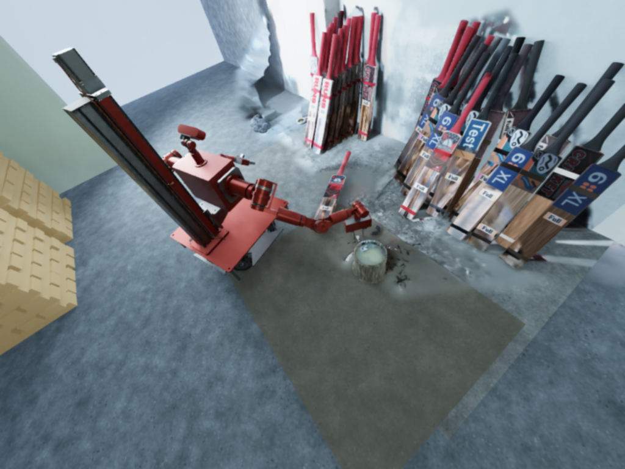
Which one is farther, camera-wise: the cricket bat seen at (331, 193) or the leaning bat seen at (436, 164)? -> cricket bat
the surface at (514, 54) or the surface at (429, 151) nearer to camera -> surface at (514, 54)
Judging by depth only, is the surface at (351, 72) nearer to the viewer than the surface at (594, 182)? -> no
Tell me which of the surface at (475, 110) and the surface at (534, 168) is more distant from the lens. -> surface at (475, 110)
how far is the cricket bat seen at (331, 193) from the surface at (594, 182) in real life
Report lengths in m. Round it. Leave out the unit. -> 1.3
